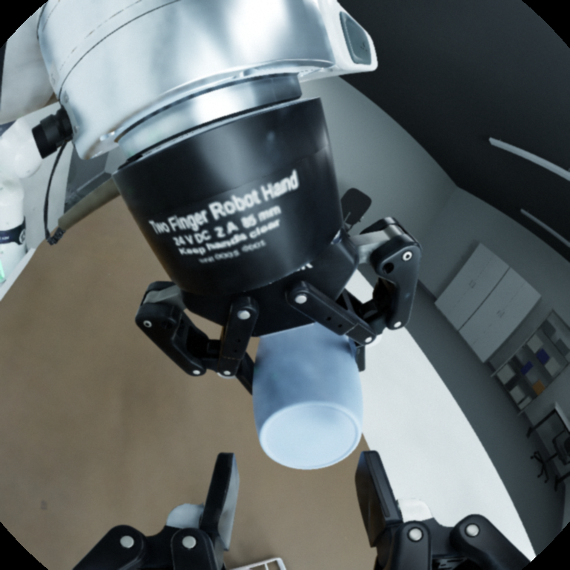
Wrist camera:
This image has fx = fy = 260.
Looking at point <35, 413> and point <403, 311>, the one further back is point <35, 413>.
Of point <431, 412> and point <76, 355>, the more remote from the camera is point <431, 412>.
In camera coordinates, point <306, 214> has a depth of seven centimetres.
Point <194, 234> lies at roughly six centimetres from the camera.
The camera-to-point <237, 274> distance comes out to seven centimetres.
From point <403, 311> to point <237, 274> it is ten centimetres.
